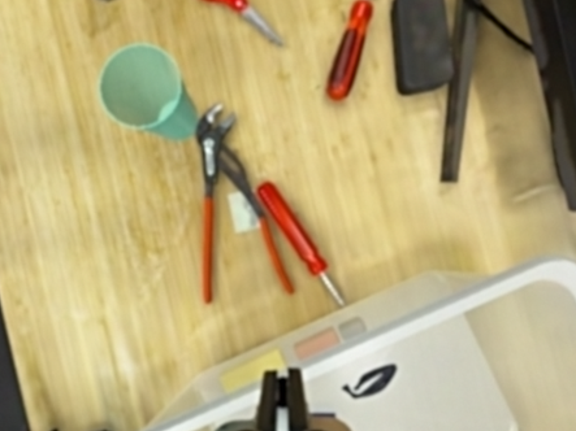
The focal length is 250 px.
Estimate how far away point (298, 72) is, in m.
0.311
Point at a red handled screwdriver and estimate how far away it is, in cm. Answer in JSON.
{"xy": [340, 75], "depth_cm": 27.6}
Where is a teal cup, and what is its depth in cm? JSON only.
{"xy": [141, 83], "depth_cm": 27.3}
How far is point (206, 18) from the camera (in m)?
0.316
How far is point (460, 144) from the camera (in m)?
0.291
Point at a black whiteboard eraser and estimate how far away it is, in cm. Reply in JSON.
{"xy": [416, 68], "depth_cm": 28.1}
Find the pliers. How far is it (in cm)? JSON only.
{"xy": [212, 148], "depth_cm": 30.2}
